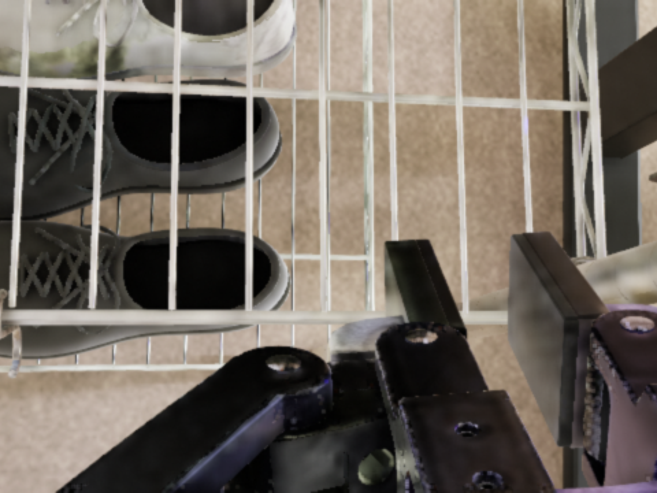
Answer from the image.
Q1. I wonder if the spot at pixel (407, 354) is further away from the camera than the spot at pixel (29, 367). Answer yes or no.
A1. No

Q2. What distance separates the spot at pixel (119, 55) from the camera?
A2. 78.7 cm from the camera.

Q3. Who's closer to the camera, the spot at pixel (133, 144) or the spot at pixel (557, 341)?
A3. That's the spot at pixel (557, 341).

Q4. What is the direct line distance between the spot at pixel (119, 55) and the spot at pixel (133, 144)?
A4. Best guess: 7.2 cm.

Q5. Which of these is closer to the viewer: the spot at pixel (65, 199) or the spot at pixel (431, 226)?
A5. The spot at pixel (65, 199) is nearer.

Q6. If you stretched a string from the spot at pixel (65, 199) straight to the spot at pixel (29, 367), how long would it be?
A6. ~13.9 cm

